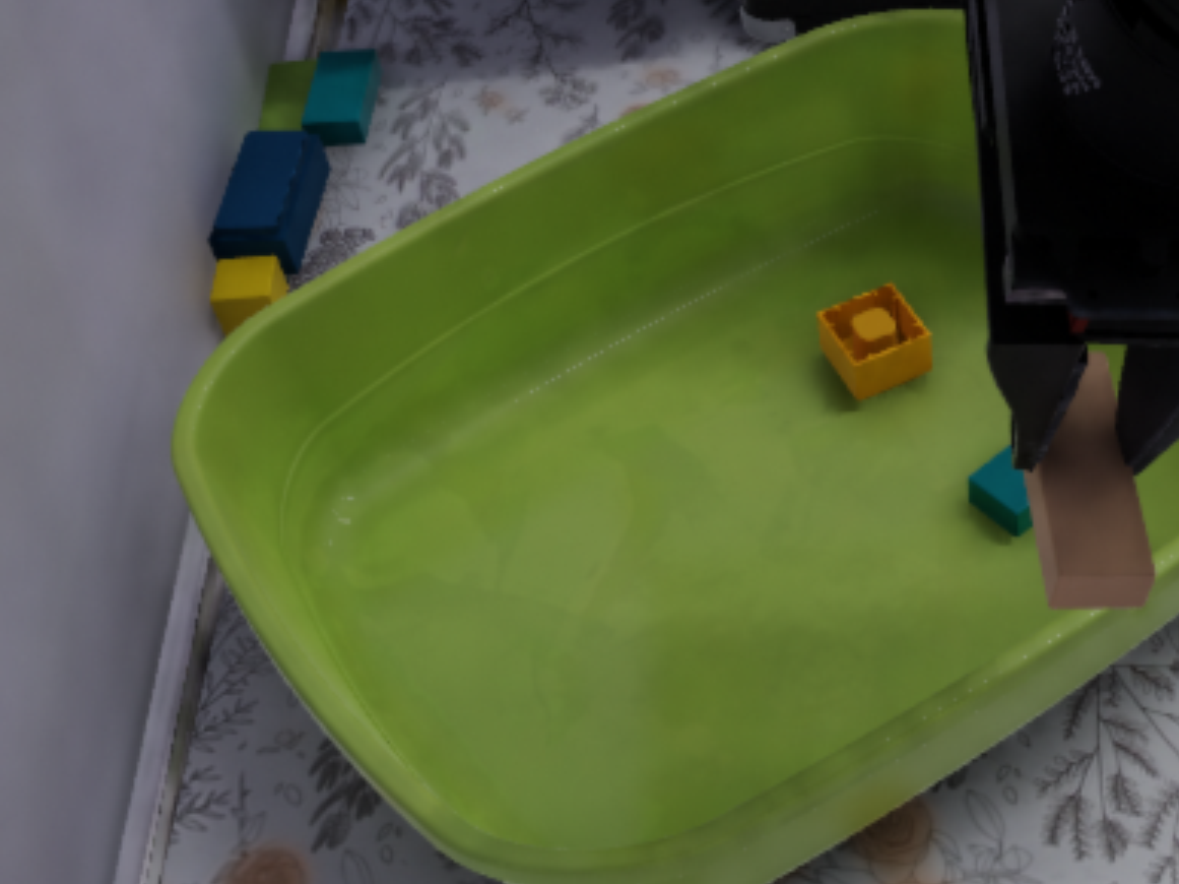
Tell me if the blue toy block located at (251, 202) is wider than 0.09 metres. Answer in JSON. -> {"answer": false}
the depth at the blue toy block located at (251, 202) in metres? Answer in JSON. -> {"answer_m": 0.819}
